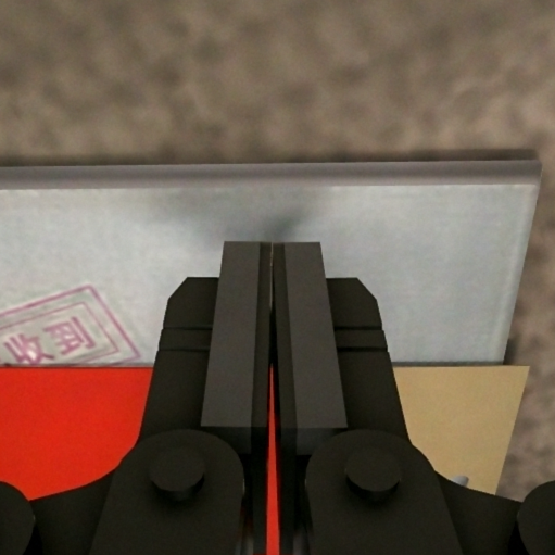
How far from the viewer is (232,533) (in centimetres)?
6.2

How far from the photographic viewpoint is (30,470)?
15.6 cm

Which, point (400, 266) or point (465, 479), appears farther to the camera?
point (465, 479)

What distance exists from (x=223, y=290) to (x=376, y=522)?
0.038 metres

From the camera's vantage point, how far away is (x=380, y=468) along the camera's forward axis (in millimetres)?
65

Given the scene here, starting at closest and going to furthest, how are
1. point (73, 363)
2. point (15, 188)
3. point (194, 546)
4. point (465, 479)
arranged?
point (194, 546)
point (15, 188)
point (73, 363)
point (465, 479)

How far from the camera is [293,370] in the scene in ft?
0.260

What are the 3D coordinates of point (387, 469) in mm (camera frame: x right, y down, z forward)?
(10, 17, 65)

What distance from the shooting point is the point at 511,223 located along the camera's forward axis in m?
0.123

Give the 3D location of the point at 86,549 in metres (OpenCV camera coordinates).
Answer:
(-0.017, 0.025, 0.066)

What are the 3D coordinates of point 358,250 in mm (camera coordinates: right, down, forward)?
(14, -5, 126)

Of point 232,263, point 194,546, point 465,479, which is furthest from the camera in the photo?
point 465,479

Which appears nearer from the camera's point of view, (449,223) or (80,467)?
(449,223)

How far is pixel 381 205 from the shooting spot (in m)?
0.121

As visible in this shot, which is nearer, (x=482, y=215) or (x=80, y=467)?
(x=482, y=215)

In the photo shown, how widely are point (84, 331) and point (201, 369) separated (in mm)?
57

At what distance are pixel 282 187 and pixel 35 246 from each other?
0.144ft

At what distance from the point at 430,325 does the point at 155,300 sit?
51mm

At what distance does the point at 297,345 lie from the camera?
3.25 inches

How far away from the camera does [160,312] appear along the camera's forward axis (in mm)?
133

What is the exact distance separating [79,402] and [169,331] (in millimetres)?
62

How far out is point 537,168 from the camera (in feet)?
0.392

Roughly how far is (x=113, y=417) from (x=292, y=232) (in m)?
0.056
